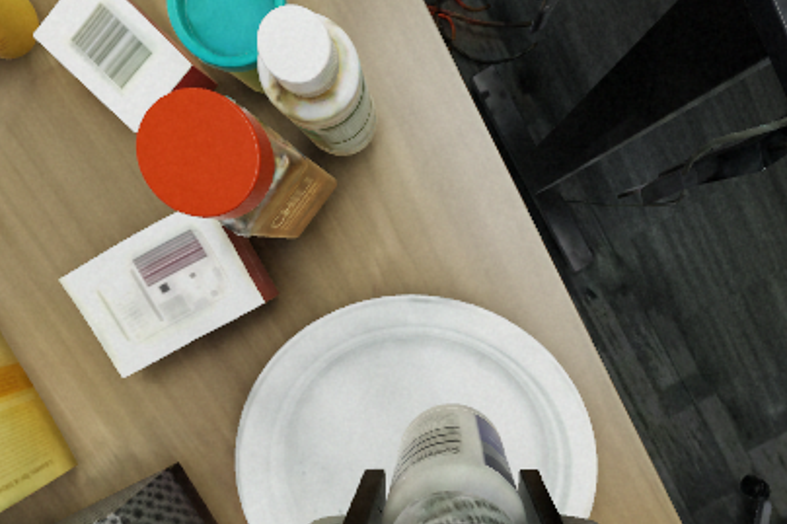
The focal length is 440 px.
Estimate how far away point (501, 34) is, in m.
1.220
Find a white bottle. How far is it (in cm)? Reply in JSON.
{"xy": [439, 450], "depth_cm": 14.4}
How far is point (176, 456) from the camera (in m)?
0.287
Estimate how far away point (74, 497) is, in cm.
29.1
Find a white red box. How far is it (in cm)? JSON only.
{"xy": [113, 293], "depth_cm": 24.2}
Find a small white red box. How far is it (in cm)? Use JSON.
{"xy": [143, 49], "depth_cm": 22.2}
